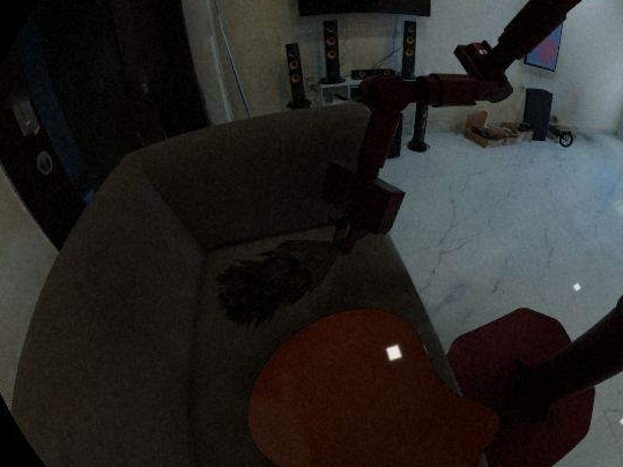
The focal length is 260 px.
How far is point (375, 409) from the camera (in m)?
0.36
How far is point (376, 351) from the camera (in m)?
0.44
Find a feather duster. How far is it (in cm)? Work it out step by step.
Pixel: (298, 262)
Opposite edges: (271, 249), (295, 302)
Apparent size = sqrt((295 - 271)^2 + (302 - 249)^2) = 58 px
Actual size: about 9.6 cm
Distance from the camera = focal length * actual size / apparent size = 260 * 9.6 / 58 = 43.0 cm
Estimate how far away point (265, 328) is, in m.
0.59
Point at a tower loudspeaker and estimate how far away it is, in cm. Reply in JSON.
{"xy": [420, 119], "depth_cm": 188.7}
